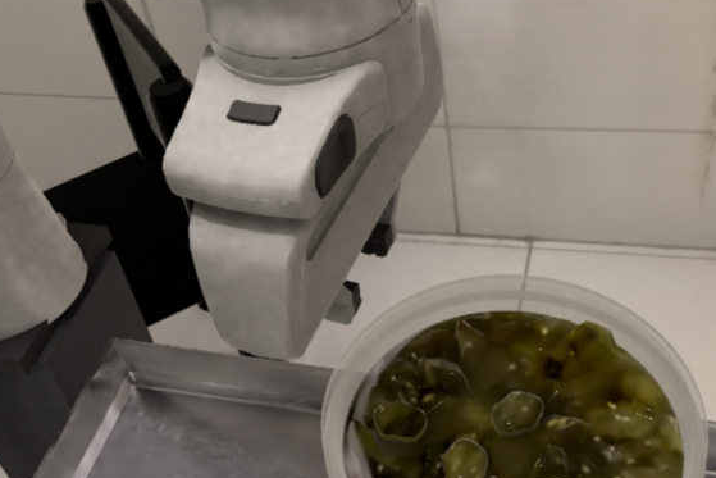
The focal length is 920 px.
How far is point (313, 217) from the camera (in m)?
0.36
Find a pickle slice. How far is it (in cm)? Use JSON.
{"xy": [468, 467], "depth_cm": 47.5}
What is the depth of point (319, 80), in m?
0.35
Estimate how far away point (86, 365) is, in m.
0.86
